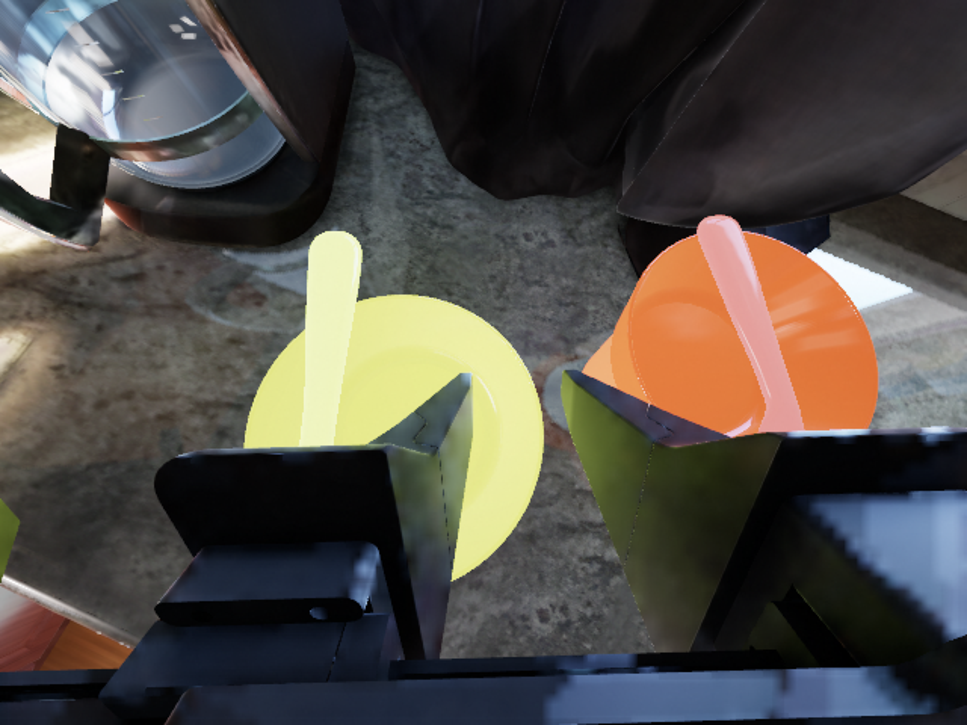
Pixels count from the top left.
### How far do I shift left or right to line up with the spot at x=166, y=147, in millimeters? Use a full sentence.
The lateral offset of the spot at x=166, y=147 from the gripper fingertips is 215 millimeters left.

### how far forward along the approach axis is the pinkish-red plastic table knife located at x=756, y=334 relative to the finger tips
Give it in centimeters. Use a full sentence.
The forward distance from the fingertips along the approach axis to the pinkish-red plastic table knife located at x=756, y=334 is 3.7 centimeters.

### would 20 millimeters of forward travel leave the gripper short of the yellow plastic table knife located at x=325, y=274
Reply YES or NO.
YES

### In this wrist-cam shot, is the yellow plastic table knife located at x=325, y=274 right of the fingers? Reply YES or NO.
NO

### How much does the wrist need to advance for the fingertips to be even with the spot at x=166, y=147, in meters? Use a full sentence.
For the fingertips to be even with the spot at x=166, y=147, the arm must advance 0.156 meters.

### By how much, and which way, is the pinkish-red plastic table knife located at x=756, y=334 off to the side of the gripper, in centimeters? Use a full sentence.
Seen from the wrist camera, the pinkish-red plastic table knife located at x=756, y=334 is offset from the fingertips by 11.0 centimeters right.

